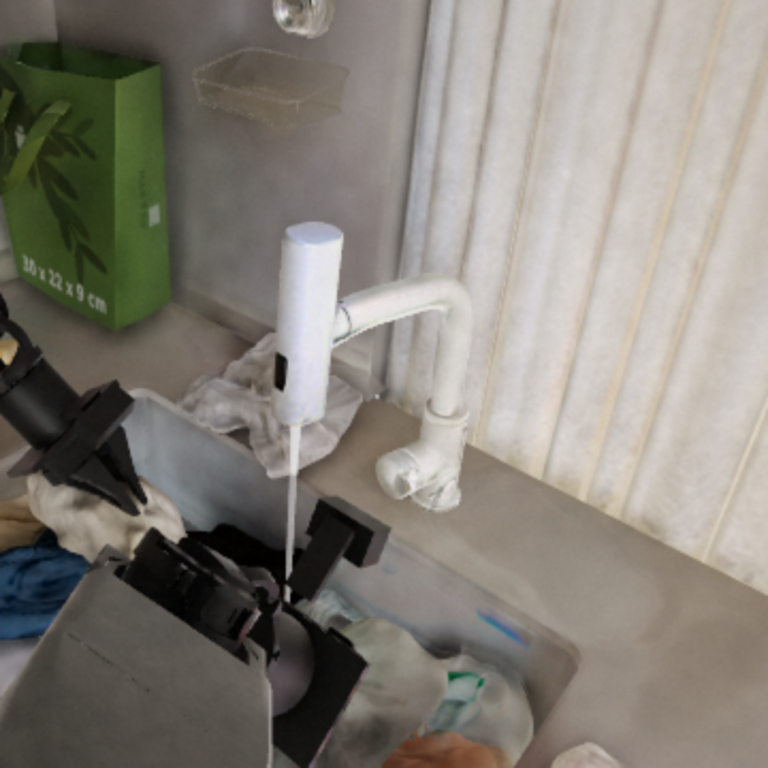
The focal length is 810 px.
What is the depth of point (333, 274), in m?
0.532
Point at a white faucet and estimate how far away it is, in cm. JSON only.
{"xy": [310, 308], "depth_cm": 53.3}
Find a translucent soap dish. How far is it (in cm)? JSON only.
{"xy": [282, 94], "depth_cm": 74.4}
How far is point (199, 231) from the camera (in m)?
0.982
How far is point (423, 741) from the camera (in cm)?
64.2
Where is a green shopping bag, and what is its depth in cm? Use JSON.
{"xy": [92, 188], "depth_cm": 91.9}
